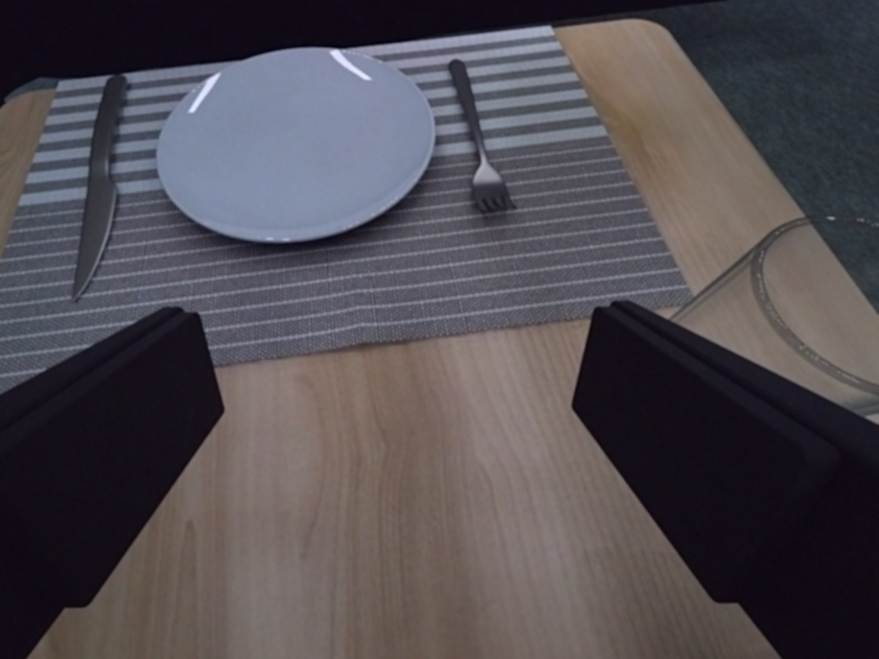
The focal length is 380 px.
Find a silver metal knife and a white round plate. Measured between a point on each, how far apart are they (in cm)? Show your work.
Silver metal knife: pixel (95, 235), depth ~ 26.6 cm
White round plate: pixel (354, 124), depth ~ 29.5 cm
Offset across the image ~ 20.3 cm
Depth offset = 29.5 - 26.6 = 2.9 cm
Total distance = sqrt(offset across the image**2 + depth offset**2) = sqrt(20.3**2 + 2.9**2) = 20.5 cm
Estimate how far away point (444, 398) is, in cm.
21.8
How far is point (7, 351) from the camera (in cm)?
23.6
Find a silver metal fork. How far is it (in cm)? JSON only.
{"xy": [487, 187], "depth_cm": 27.3}
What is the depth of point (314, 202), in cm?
26.5
